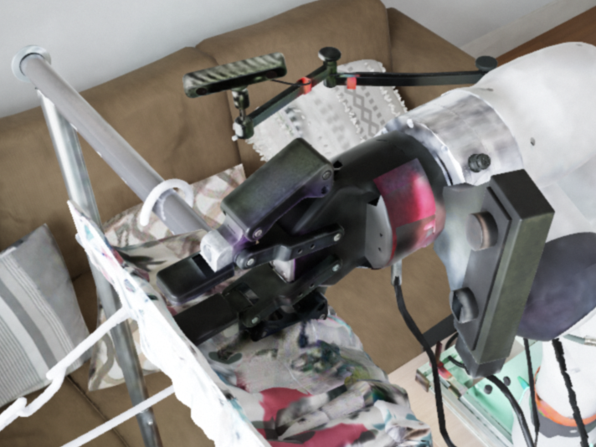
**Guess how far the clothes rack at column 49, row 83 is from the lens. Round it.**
Approximately 75 centimeters.

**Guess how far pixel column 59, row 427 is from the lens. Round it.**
Approximately 185 centimeters.

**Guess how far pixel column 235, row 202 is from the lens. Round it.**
Approximately 42 centimeters.

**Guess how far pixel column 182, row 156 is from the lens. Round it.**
Approximately 219 centimeters.

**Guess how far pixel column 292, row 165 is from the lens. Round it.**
Approximately 43 centimeters.

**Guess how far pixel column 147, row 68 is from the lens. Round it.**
Approximately 221 centimeters.

